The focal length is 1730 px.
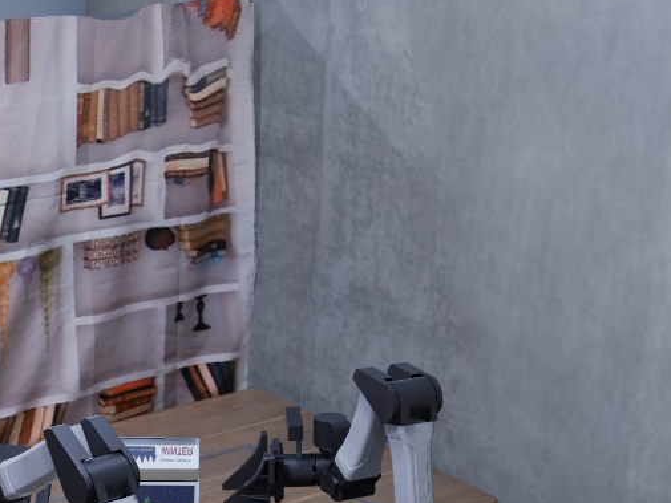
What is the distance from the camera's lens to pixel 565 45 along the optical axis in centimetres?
297.8

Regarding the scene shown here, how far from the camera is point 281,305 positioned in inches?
144.38

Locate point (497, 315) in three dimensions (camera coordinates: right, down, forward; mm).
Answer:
(299, 117, 3179)

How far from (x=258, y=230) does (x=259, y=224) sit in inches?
0.51

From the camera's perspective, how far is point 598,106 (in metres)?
2.939

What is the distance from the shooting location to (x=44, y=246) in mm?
3320

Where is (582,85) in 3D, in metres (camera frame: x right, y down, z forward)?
(0.421, -0.282, 2.960)

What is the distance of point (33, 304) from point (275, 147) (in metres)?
0.625

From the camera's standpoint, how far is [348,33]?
3399mm

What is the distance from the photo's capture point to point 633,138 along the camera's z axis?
2.890m

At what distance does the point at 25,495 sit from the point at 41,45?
1003 millimetres

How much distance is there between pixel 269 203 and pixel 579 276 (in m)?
0.868

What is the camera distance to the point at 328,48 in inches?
135.81

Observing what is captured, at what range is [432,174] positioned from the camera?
128.60 inches

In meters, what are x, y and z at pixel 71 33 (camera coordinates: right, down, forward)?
(-0.494, -0.407, 3.252)

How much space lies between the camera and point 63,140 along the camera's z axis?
10.778 feet
